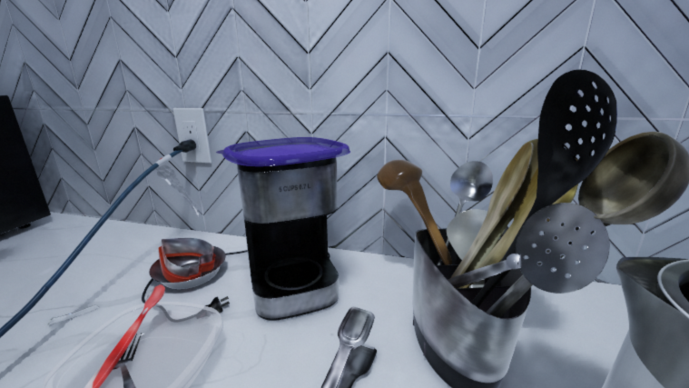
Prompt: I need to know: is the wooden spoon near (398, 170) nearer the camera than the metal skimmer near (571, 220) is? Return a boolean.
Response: False

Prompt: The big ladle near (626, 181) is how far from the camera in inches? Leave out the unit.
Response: 10.8

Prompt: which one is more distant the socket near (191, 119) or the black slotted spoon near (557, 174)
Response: socket

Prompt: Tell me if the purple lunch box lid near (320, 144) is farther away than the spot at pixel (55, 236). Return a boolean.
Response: False

